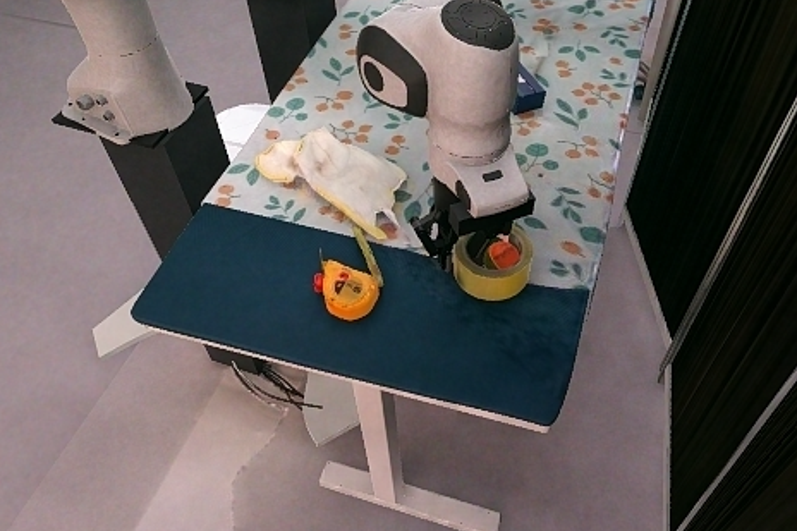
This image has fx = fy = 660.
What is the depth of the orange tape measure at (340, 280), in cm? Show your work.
True size ≈ 8.7 cm
Opposite edges: (317, 292), (375, 263)
Size in pixels = √((375 − 317)² + (292 − 263)²) = 65 px
Distance = focal length × true size ÷ size in pixels = 660 × 8.7 ÷ 65 = 88.3 cm
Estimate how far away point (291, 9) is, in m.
1.419
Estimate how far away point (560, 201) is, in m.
1.000
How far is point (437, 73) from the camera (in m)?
0.628
